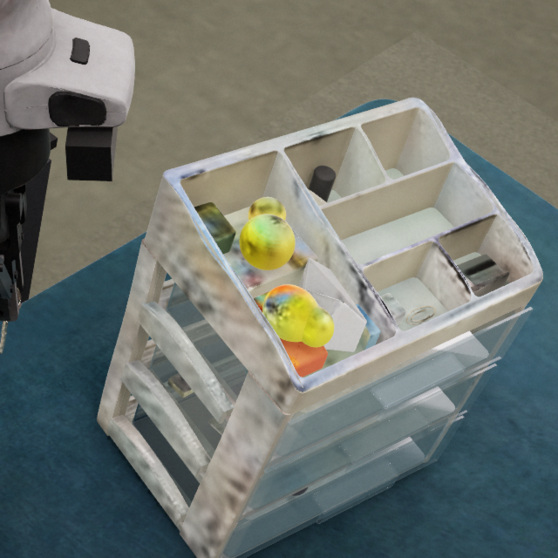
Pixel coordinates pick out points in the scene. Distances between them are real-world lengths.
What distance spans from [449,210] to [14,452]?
34.3cm

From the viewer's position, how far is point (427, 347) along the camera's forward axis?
940 mm

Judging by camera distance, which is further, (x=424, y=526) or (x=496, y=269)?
(x=424, y=526)

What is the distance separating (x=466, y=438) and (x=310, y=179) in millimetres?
268

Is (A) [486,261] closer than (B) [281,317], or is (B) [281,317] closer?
(B) [281,317]

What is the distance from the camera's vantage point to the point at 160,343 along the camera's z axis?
3.178 ft

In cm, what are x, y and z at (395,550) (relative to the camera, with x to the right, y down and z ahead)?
(8.2, 19.1, 106.1)

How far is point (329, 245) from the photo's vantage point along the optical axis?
0.94 meters

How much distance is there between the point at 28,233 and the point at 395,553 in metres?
0.45

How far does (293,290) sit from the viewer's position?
2.898 feet

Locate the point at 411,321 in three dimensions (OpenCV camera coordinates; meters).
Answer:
(0.084, 0.027, 0.955)

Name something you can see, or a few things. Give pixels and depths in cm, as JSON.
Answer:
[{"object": "round yellow toy", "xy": [263, 237], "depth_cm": 90.6}, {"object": "white drawer organizer", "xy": [265, 478], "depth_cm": 92.8}]

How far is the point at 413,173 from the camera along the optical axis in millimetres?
992

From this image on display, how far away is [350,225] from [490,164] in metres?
0.44

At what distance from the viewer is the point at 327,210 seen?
0.95 meters

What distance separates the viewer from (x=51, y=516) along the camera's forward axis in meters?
1.01

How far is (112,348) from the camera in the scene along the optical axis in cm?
113.3

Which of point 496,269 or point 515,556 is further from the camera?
point 515,556
